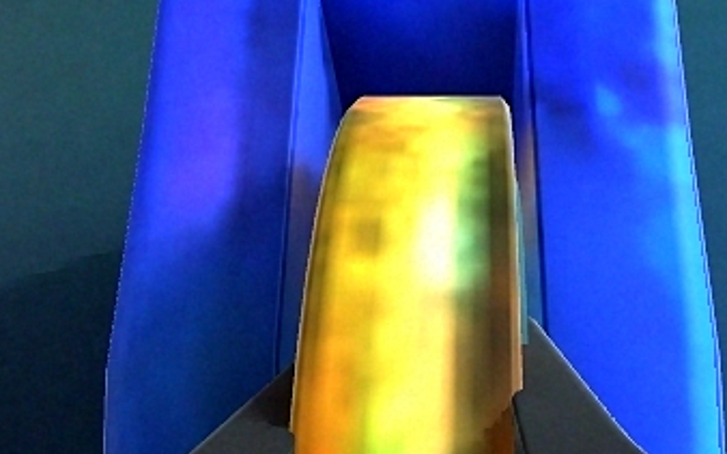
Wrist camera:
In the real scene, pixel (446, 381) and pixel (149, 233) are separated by 5.7 cm, point to point.
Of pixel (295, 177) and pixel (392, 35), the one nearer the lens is pixel (295, 177).
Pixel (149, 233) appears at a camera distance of 12.3 cm.
